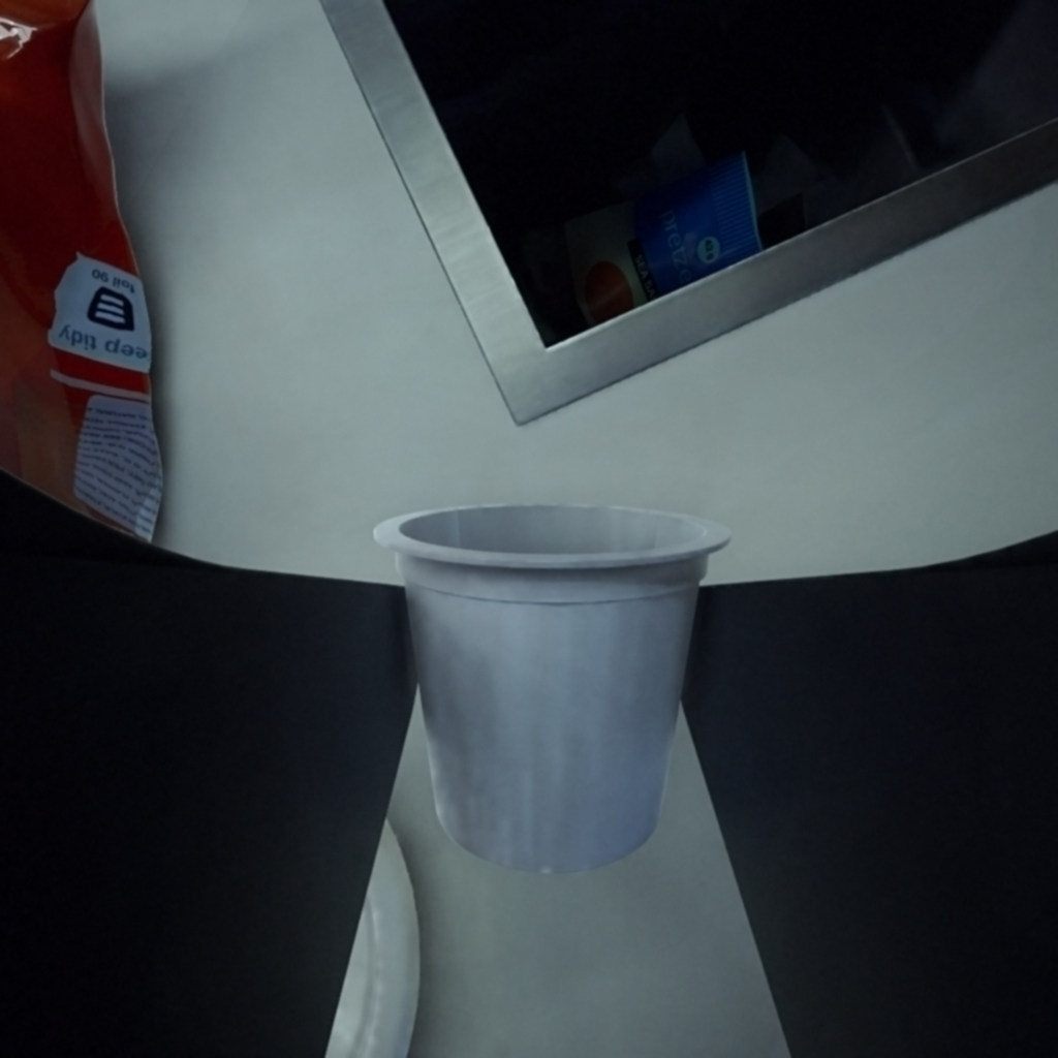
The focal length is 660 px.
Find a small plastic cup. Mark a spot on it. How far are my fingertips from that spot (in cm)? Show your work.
Where the fingertips would meet: pixel (544, 613), depth: about 10.6 cm
Small plastic cup: pixel (515, 667), depth: about 7.8 cm
Ahead = object depth - fingertip depth = 7.8 - 10.6 = -2.8 cm
Right of the fingertips: about -0.4 cm
Down from the fingertips: about 0.3 cm
Distance = sqrt(ahead^2 + right^2 + down^2) = sqrt((-2.8)^2 + (-0.4)^2 + 0.3^2) = 2.8 cm
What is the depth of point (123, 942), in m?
0.033
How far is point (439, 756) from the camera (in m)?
0.090
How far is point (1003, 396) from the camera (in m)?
0.191
